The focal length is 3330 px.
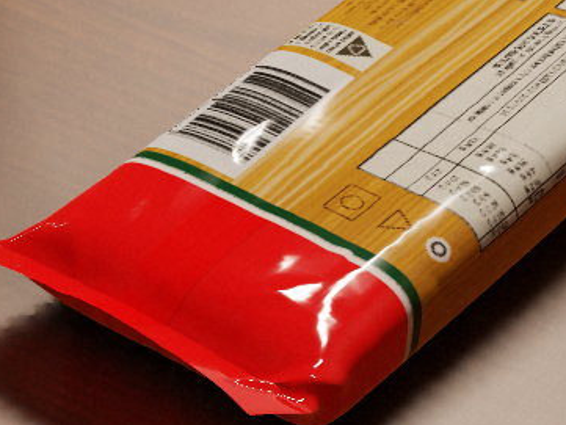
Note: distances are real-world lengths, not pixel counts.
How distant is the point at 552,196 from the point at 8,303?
0.419 feet

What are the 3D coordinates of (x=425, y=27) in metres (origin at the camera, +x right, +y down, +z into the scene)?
(0.035, -0.045, 0.805)

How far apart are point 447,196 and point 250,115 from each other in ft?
0.179

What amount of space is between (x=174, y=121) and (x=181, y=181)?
0.243 ft

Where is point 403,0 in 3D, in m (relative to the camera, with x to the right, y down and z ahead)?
(0.030, -0.052, 0.813)

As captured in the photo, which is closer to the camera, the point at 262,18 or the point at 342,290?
the point at 342,290

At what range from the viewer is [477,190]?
0.753m

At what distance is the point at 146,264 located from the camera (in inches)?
28.97

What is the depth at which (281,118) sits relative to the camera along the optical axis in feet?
2.543

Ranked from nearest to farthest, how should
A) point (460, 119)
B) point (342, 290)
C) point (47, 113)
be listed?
1. point (342, 290)
2. point (460, 119)
3. point (47, 113)

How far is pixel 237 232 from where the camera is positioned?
2.434 ft

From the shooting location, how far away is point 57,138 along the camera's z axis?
0.820 meters

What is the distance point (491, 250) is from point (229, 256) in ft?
0.201

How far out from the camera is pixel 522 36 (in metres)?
0.805

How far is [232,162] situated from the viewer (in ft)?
2.500

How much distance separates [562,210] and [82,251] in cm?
11.6

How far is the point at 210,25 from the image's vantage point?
866 mm

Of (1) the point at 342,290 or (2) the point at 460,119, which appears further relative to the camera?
(2) the point at 460,119

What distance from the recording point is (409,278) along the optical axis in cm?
73.2

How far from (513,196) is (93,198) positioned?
9.5 centimetres

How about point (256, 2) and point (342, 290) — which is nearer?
point (342, 290)

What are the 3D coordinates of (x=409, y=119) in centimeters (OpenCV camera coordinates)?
(3.0, -2.2, 77.7)

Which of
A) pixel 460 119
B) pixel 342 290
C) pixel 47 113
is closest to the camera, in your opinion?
pixel 342 290
